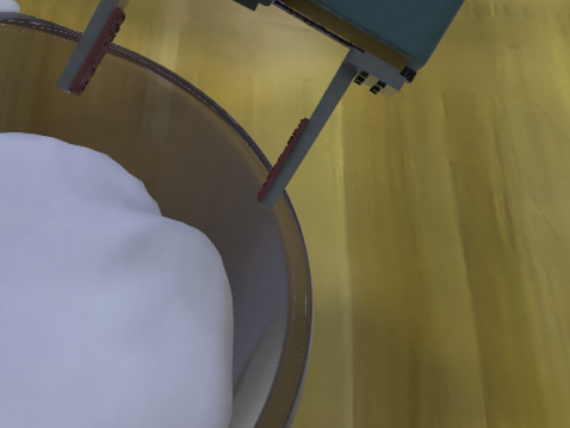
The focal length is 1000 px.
Q1. Tell me the distance from the viewpoint to the spot at (x=198, y=367). Use centimeters.
A1. Around 48.2 cm.

Q2. Depth of the spot at (x=211, y=371) from the viewer (centimeters)?
A2. Depth: 48.7 cm.

Q3. Depth of the spot at (x=111, y=372) from the viewer (centimeters)?
A3. Roughly 46.0 cm from the viewpoint.

